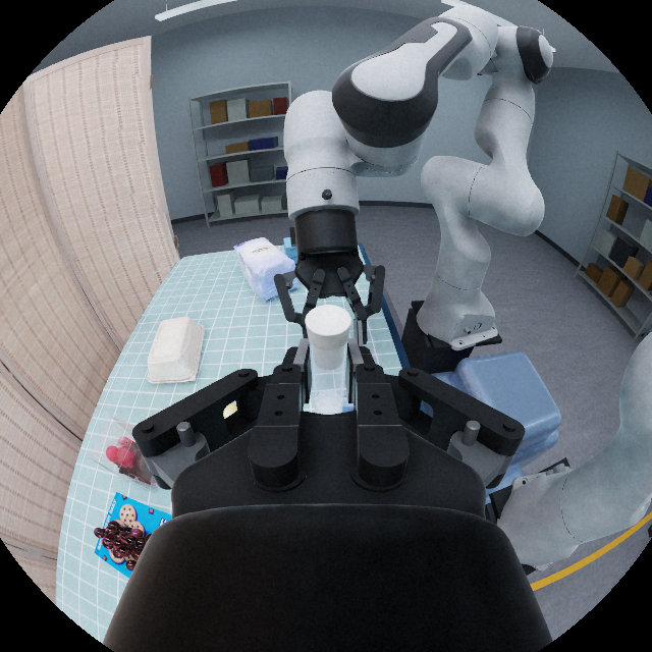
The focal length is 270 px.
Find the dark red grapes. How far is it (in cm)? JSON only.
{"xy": [119, 536], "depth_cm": 20.2}
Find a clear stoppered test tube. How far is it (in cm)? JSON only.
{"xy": [328, 395], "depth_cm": 14.6}
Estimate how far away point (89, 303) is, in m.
0.796
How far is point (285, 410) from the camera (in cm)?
7.7
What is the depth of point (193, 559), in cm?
1.9
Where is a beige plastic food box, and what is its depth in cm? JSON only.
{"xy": [178, 336], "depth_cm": 53.0}
